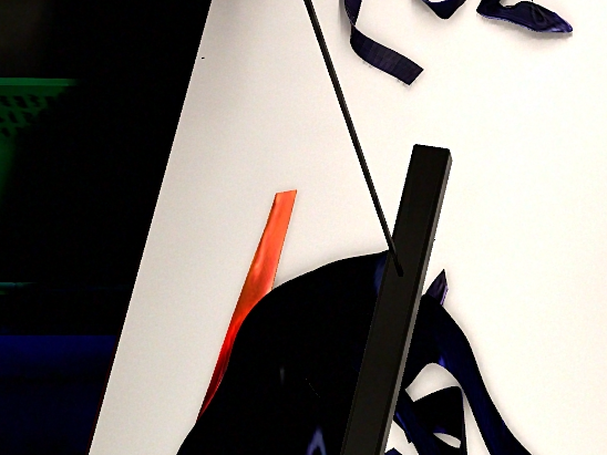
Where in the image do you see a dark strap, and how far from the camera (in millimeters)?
(407, 72), 4612 millimeters

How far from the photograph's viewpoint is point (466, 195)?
451.5 centimetres

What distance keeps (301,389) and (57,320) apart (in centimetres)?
104.9

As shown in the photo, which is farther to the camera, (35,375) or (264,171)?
(35,375)

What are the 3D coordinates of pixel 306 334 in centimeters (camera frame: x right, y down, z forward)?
(0.4, 16.7, 443.3)

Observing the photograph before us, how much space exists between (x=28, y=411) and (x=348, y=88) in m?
1.065

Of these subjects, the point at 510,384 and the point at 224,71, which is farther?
the point at 224,71

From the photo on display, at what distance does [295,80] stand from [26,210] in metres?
1.002

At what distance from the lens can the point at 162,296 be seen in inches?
178.39

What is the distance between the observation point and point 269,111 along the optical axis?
463.2 cm

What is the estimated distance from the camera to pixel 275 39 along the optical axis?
468.3 centimetres

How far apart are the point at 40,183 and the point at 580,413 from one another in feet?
5.021

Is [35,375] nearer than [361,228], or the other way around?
[361,228]

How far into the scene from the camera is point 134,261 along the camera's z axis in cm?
539.7

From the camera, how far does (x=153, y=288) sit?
4.539 meters

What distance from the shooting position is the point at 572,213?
4.474 metres

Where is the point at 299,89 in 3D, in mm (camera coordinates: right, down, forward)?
(-6, -226, 4639)

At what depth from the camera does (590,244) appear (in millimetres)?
4447
